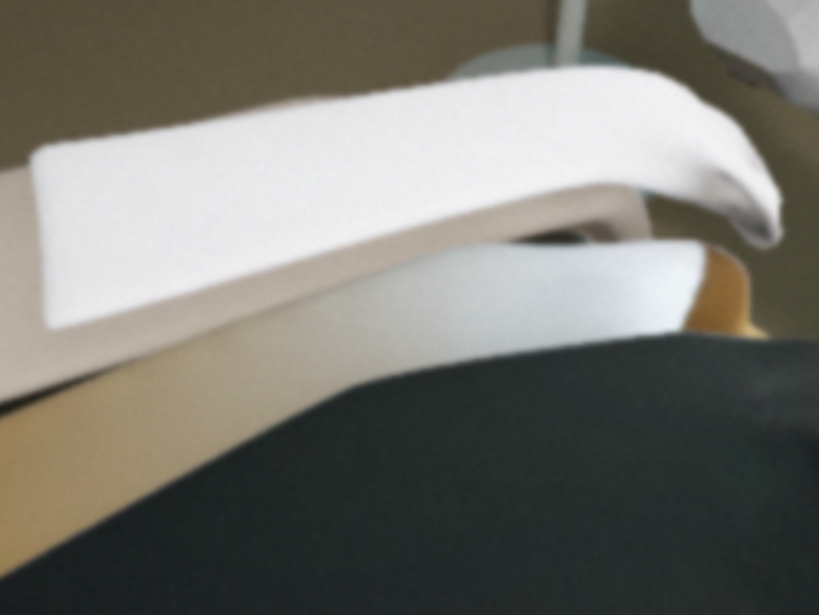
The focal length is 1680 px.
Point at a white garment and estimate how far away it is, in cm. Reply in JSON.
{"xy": [307, 169], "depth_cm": 69.7}
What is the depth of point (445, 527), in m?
0.553
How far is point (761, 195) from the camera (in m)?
0.737
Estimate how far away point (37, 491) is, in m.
0.626
